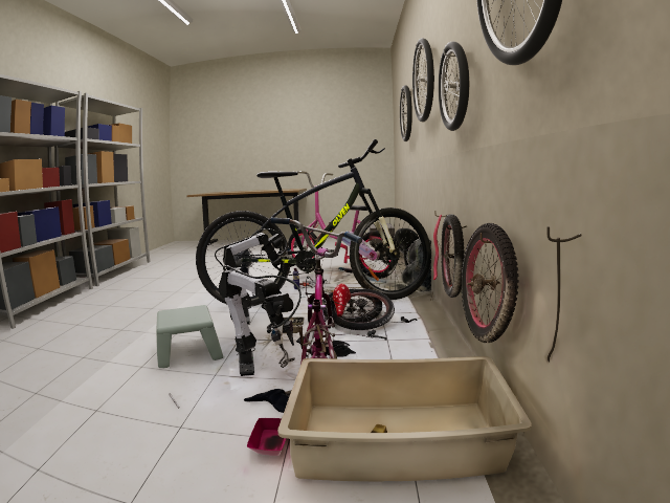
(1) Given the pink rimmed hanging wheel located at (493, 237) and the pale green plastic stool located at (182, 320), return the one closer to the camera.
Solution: pink rimmed hanging wheel
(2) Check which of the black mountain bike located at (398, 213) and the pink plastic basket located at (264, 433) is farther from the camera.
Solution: black mountain bike
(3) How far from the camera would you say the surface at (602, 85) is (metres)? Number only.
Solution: 0.63
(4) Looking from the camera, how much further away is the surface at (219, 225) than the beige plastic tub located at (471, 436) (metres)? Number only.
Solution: 1.55
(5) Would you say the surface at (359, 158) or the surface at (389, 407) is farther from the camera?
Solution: surface at (359, 158)
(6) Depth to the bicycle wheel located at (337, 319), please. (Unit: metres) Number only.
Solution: 2.05
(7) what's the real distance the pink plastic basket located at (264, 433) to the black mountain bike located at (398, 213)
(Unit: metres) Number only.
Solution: 1.82
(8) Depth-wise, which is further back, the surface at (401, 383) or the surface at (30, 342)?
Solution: surface at (30, 342)
